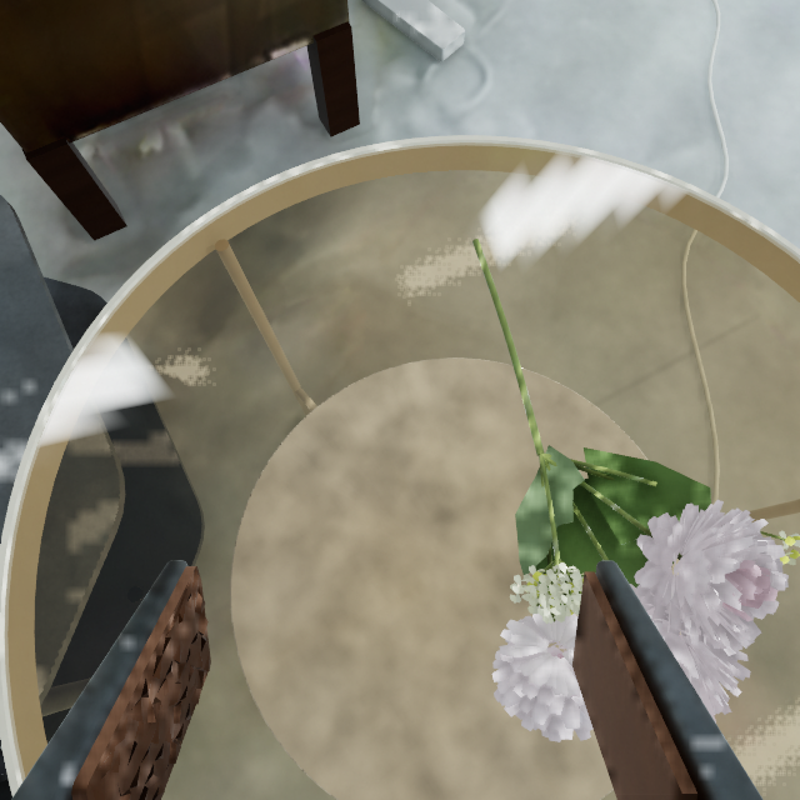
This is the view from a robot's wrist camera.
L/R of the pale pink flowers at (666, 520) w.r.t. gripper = right
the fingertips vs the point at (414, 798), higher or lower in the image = higher
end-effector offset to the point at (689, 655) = right by 5.4in, down by 5.1in and forward by 4.9in
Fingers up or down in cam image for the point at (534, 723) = down
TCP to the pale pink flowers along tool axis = 6.0in
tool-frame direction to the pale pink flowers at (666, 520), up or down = down
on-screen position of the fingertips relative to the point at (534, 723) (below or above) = above
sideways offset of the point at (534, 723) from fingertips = right by 2.7in
